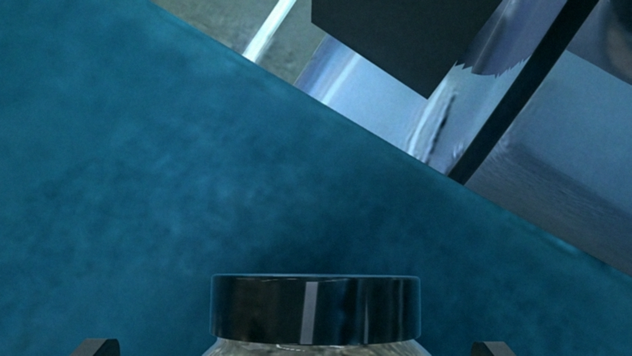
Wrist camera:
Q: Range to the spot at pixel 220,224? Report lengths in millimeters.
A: It's 214 mm away.
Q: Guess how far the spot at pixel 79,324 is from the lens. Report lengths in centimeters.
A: About 20.8 cm from the camera.
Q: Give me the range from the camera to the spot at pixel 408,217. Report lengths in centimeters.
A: Roughly 21.6 cm from the viewpoint.
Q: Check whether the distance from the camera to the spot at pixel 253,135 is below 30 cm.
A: Yes
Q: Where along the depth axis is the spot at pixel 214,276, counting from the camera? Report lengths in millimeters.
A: Its depth is about 168 mm.
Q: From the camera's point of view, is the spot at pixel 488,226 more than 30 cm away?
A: No
